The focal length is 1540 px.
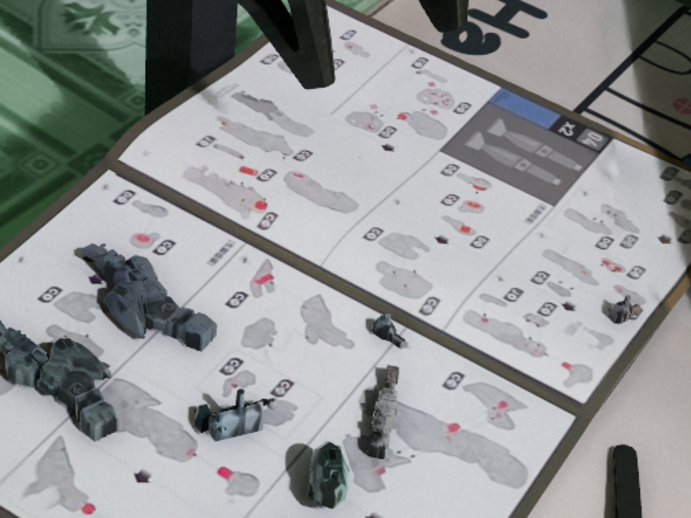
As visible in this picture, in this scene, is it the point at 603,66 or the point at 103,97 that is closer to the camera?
the point at 603,66

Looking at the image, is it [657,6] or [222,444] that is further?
[657,6]

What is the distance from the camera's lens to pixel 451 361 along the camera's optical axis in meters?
0.645

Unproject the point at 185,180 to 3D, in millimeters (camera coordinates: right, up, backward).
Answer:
(-73, 36, -702)

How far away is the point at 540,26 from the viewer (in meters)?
0.833

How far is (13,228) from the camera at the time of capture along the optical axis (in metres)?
1.081

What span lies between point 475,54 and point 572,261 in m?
0.161

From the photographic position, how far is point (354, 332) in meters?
0.652

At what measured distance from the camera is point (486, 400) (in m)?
0.632

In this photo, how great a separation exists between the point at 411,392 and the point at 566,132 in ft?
0.646

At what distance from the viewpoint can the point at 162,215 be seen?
0.690 meters

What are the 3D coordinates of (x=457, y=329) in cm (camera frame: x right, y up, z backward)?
(4.8, -3.0, -65.5)

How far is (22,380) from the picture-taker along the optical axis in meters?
0.607

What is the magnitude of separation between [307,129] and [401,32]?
0.101 metres

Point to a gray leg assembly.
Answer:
(133, 298)

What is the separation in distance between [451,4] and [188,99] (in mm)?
215

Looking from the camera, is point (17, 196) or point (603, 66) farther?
point (17, 196)

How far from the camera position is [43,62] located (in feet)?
3.988

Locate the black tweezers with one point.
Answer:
(631, 488)
